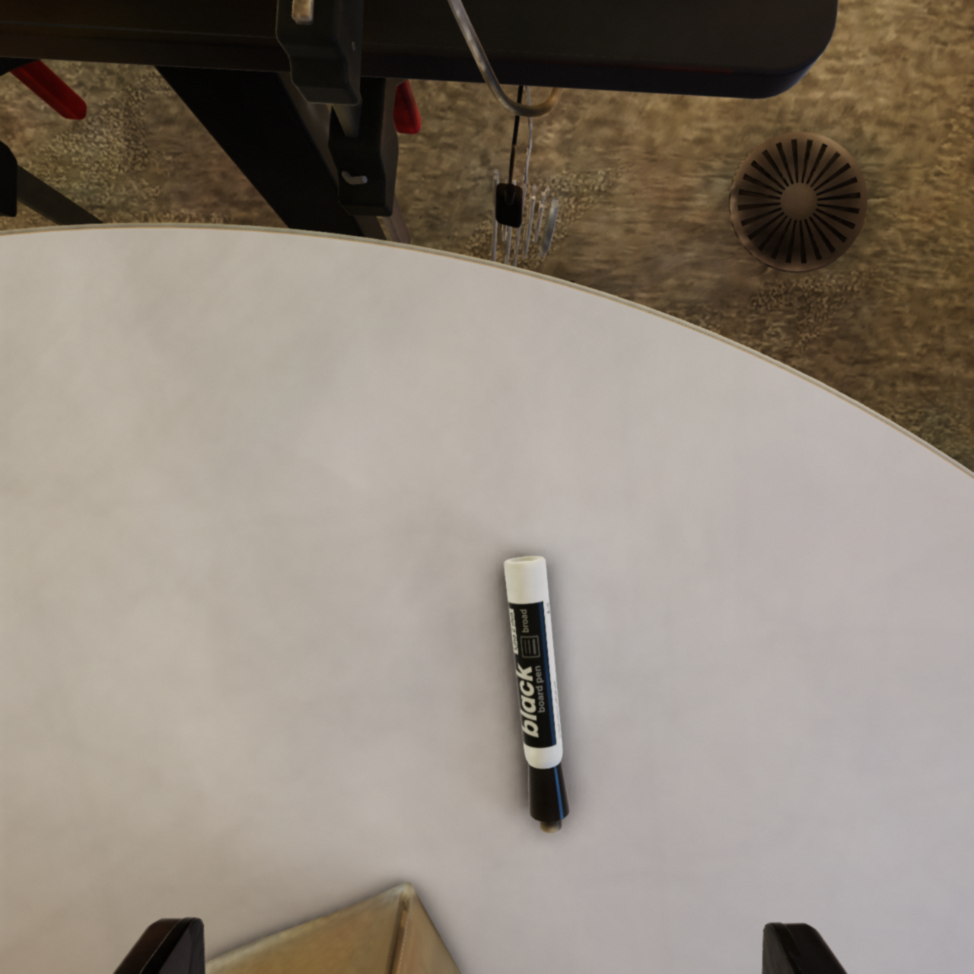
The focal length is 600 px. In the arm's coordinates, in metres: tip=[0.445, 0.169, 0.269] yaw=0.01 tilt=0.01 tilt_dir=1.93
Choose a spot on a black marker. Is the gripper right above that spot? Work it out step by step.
Black marker: pixel (540, 652)
Spot straight below the gripper: (486, 630)
Offset right in the picture ≈ 0.024 m
Offset up in the picture ≈ -0.004 m
Picture right, in the arm's axes = (cos(yaw), sin(yaw)) = (cos(0.01), sin(0.01)) = (1.000, 0.010)
Picture up, in the arm's axes = (-sin(yaw), cos(yaw)) = (-0.010, 1.000)
Move = offset right × picture right + offset up × picture up = 0.024 × (1.000, 0.010) + (-0.004) × (-0.010, 1.000) = (0.024, -0.004) m
New position = tip + move = (0.445, 0.169) + (0.024, -0.004) = (0.469, 0.165) m
Distance to move = √(0.024² + (-0.004)²) = 0.024 m
Lined up (within 0.02 m)? 0.024 ≥ 0.02, so no
